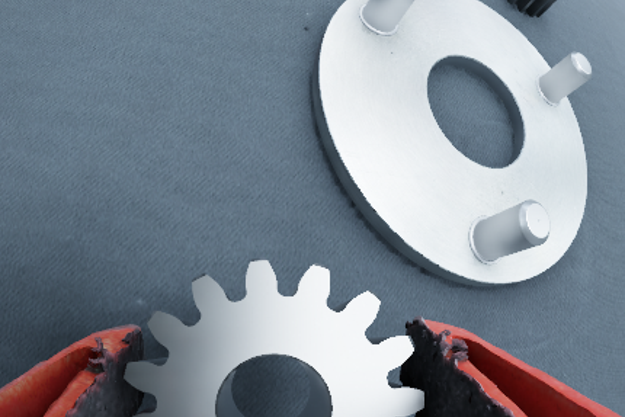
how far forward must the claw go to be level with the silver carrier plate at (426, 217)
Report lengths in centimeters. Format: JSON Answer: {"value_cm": 6.4}
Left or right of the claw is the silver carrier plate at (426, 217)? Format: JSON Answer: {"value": "right"}
